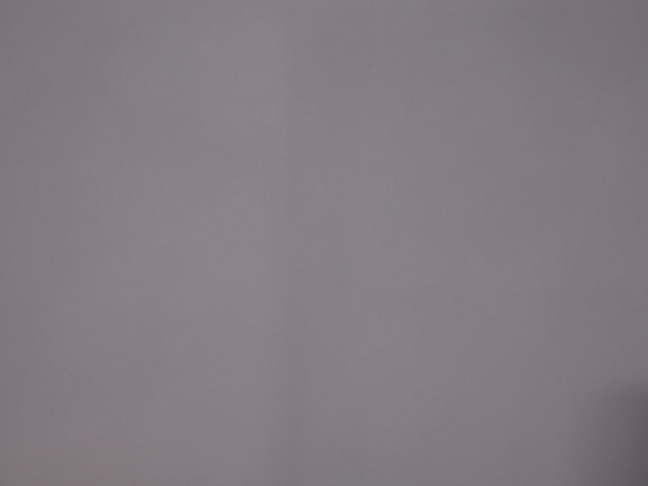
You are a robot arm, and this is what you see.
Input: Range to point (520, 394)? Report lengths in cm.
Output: I'd say 12.8 centimetres.
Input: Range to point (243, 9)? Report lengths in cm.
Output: I'd say 15.6 centimetres.
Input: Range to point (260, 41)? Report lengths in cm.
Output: I'd say 15.3 centimetres.
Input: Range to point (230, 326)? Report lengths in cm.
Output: I'd say 13.3 centimetres.
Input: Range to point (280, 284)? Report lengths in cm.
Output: I'd say 13.6 centimetres.
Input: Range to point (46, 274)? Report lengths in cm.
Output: I'd say 13.6 centimetres.
